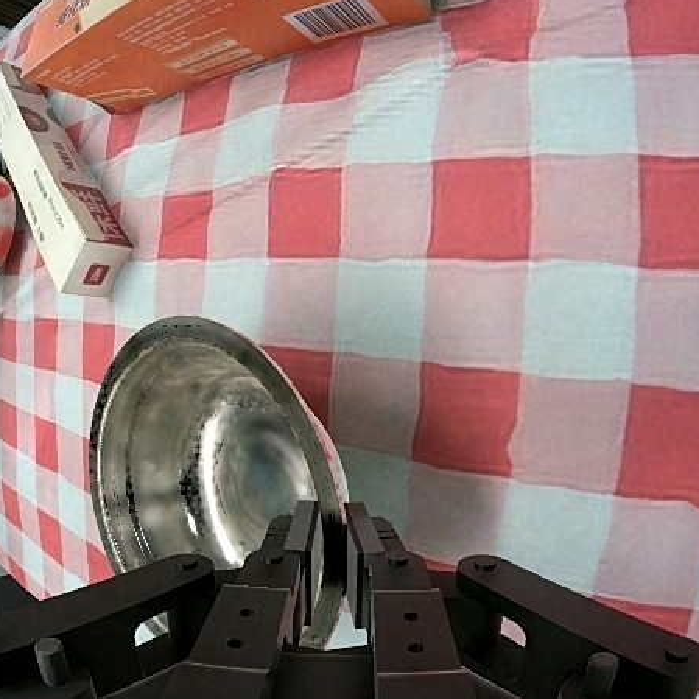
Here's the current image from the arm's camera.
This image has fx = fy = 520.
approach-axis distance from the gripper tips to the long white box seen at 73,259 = 13 cm
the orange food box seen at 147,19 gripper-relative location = 9 cm to the left, 20 cm up, 6 cm forward
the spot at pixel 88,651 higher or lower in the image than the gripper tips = lower
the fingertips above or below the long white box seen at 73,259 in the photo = below
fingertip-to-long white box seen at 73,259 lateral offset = 15 cm to the left
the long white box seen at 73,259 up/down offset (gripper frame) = 10 cm up
